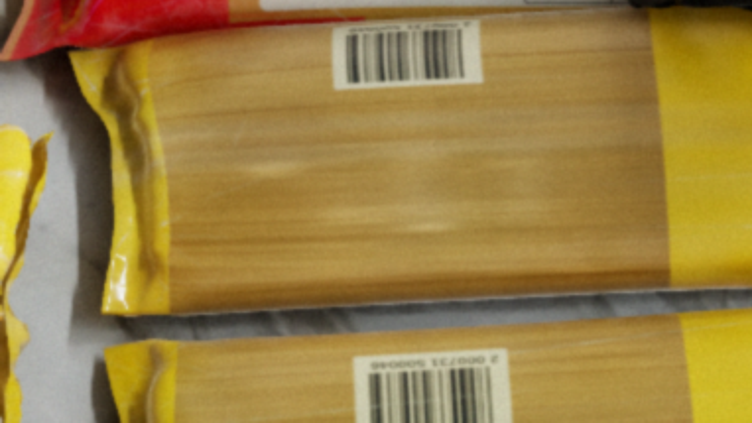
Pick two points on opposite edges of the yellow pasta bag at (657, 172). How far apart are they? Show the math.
Real size ≈ 7.6 cm
Opposite edges: (652, 7), (662, 291)
Size in the image = √((662 - 652)² + (291 - 7)²) = 284 px
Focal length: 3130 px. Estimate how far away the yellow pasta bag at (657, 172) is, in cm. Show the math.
Distance = focal length · real size / size in the image = 3130 · 7.6 / 284 = 83.8 cm
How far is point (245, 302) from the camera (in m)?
0.783
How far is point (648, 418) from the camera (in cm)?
76.0
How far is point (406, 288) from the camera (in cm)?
78.6
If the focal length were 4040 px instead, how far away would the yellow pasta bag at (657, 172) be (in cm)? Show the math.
Distance = focal length · real size / size in the image = 4040 · 7.6 / 284 = 108.1 cm
